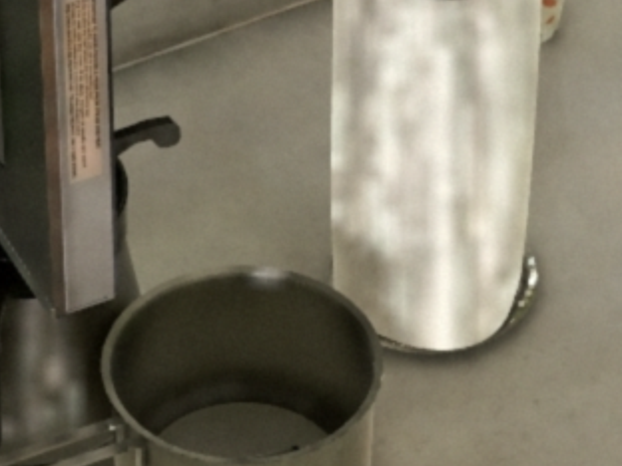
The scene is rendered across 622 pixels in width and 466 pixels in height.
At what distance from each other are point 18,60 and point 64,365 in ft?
2.297

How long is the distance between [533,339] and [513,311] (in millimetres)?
23

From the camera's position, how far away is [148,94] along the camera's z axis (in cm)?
248.6

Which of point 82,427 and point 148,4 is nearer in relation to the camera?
point 82,427

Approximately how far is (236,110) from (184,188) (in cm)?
9.0

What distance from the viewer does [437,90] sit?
2.158m

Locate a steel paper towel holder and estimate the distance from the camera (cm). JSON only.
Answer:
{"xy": [525, 289], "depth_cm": 232.6}

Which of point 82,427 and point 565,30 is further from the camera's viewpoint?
point 565,30

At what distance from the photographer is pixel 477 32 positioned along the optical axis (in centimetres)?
213.2

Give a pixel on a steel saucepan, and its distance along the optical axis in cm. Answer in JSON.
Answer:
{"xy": [276, 377], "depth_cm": 225.7}

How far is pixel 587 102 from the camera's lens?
2485 mm

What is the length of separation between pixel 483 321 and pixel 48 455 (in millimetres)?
298

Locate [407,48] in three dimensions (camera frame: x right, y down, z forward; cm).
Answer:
(5.9, -11.2, 214.1)

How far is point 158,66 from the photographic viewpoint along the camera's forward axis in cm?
250.9

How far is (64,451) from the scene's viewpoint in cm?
220.3

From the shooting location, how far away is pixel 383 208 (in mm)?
2224

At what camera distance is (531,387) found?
89.53 inches

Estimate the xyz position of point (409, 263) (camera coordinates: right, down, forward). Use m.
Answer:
(0.063, 0.020, 2.247)

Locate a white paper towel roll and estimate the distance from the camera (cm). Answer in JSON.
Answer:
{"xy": [453, 160], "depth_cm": 219.4}
